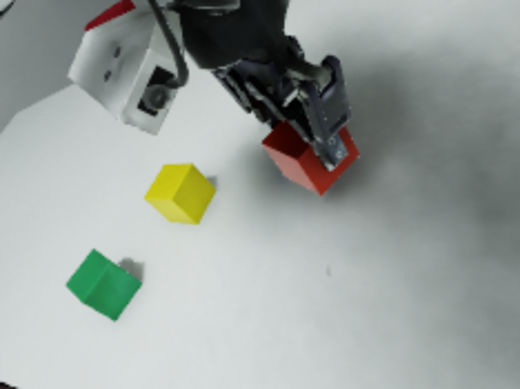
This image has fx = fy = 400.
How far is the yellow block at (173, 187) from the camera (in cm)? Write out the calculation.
Physical size ≈ 6.7 cm
Edge pixels: (155, 176), (206, 208)
Size in pixels = √((206 - 155)² + (208 - 176)²) = 60 px
Distance from the camera = focal length · physical size / size in pixels = 400 · 6.7 / 60 = 44.7 cm
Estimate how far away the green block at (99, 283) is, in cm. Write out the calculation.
Physical size ≈ 6.7 cm
Edge pixels: (77, 268), (128, 304)
Size in pixels = √((128 - 77)² + (304 - 268)²) = 62 px
Distance from the camera = focal length · physical size / size in pixels = 400 · 6.7 / 62 = 43.2 cm
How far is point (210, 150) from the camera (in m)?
0.518
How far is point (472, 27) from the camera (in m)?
0.380
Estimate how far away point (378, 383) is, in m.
0.247
